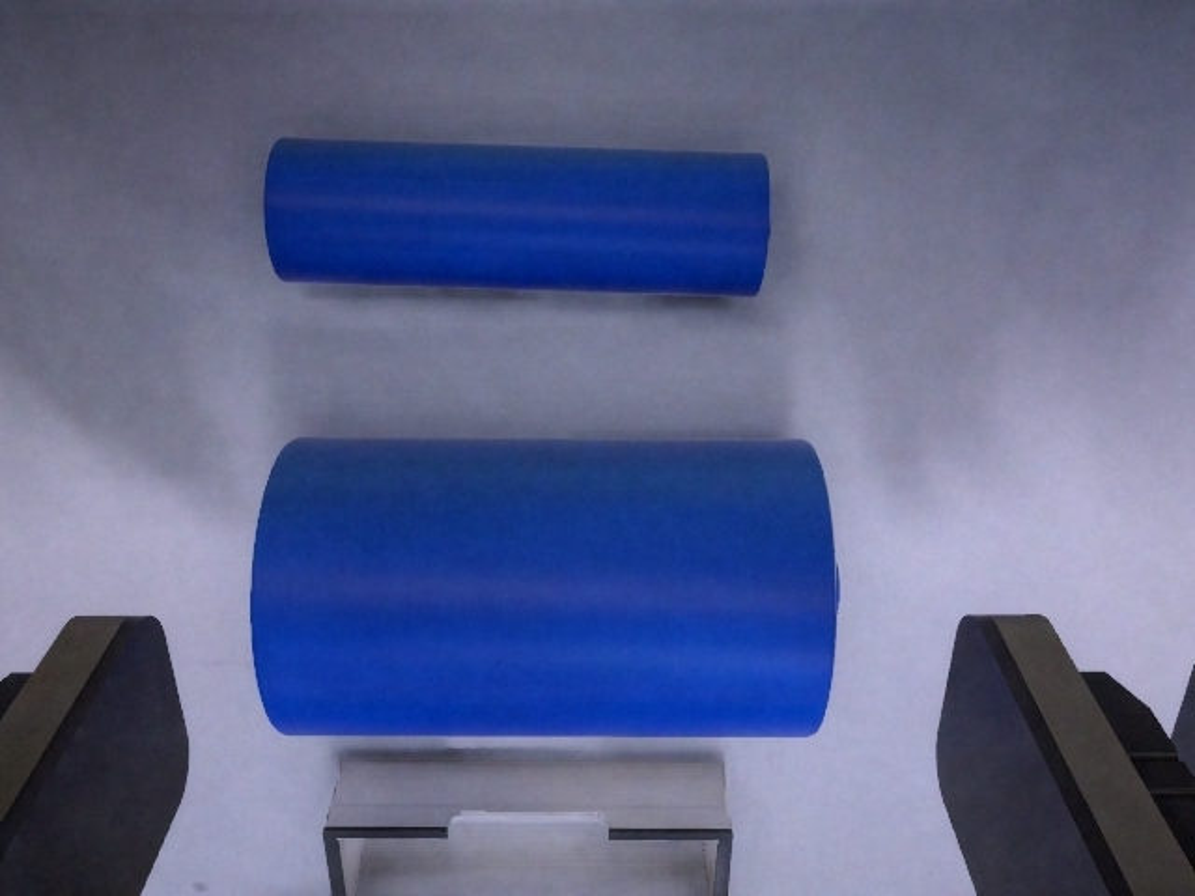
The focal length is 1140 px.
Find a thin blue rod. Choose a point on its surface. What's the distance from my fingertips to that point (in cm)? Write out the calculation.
Where the fingertips would meet: pixel (562, 670), depth ≈ 11.4 cm
Thin blue rod: pixel (350, 200), depth ≈ 11.0 cm
Ahead = object depth − fingertip depth = 11.0 − 11.4 = -0.4 cm
Right of the fingertips ≈ -2.0 cm
Down from the fingertips ≈ -4.6 cm
Total distance = √(ahead² + right² + down²) = √((-0.4)² + (-2.0)² + (-4.6)²) = 5.0 cm
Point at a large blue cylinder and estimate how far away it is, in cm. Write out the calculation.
Location: (361, 564)
Edge pixels: (250, 587), (839, 587)
Size in the image = 839 − 250 = 589 px
True size ≈ 5.7 cm
Depth = focal length × true size / size in the image = 1140 × 5.7 / 589 = 11.0 cm
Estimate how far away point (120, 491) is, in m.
0.141
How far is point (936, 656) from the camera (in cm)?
15.3
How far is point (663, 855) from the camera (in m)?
0.167
